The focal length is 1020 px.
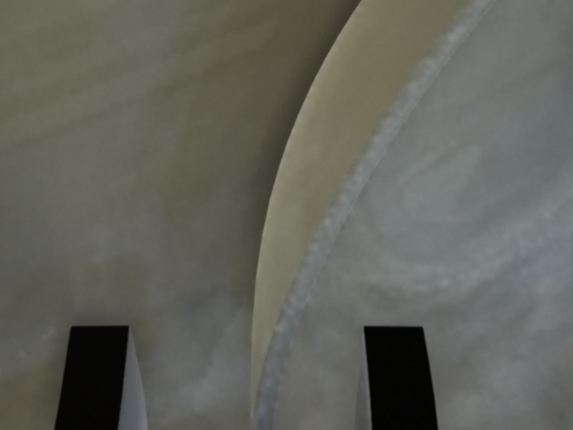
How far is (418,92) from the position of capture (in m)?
0.09

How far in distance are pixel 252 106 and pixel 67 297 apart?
3.4cm

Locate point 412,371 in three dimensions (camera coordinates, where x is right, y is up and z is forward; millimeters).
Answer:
(14, -17, 110)

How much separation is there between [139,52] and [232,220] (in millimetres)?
35

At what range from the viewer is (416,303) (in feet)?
0.56

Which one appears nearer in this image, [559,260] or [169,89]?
[169,89]

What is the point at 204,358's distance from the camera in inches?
6.21

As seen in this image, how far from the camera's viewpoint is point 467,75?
14.3cm

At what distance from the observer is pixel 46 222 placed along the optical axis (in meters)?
0.12

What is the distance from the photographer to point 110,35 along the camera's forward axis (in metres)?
0.11

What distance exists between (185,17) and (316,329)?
0.06 metres

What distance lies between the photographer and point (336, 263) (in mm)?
151

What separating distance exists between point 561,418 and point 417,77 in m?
0.12

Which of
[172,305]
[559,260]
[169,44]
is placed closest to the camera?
[169,44]

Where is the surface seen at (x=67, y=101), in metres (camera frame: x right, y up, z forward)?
(-0.024, 0.012, 0.112)

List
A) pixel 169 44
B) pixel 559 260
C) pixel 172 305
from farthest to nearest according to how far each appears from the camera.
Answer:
pixel 559 260 > pixel 172 305 > pixel 169 44

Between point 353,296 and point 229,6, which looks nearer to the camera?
point 229,6

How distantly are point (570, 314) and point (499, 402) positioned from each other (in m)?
0.02

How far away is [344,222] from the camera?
14.7 centimetres

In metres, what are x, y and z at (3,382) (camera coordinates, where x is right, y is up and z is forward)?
(-0.037, -0.022, 0.134)

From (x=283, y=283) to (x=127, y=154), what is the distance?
0.03 m

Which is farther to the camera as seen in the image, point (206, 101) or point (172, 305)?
point (172, 305)

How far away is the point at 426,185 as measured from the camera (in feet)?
0.51
